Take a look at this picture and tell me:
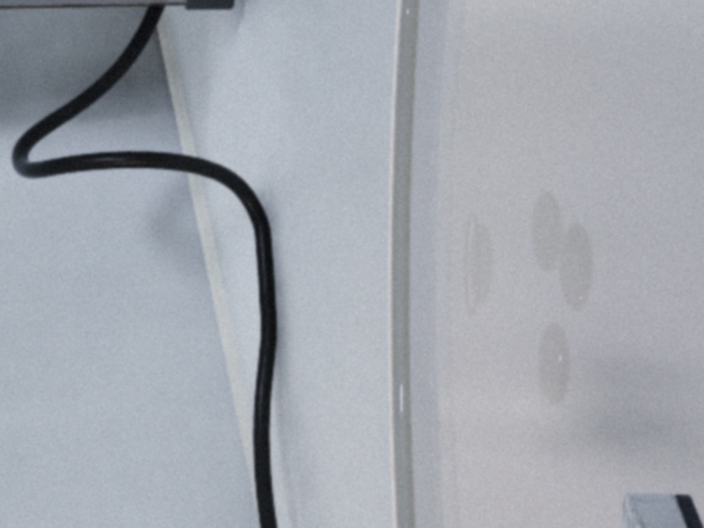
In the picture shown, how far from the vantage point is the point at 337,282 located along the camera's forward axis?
583 millimetres

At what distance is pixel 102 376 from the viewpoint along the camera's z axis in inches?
29.60

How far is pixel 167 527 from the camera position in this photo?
714 millimetres

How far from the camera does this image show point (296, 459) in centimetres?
66.6

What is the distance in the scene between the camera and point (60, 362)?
75.2 cm

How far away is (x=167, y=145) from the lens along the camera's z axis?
836mm

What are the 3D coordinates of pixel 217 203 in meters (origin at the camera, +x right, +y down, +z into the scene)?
(-0.063, -0.029, 0.784)

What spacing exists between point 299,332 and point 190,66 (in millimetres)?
227

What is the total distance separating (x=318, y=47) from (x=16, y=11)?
0.336 meters

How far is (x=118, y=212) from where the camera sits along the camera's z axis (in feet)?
2.646

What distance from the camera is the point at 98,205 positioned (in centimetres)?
80.7

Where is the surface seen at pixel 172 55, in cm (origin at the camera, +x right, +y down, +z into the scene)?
(-9.4, -10.9, 86.7)

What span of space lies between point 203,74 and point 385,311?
0.298 m
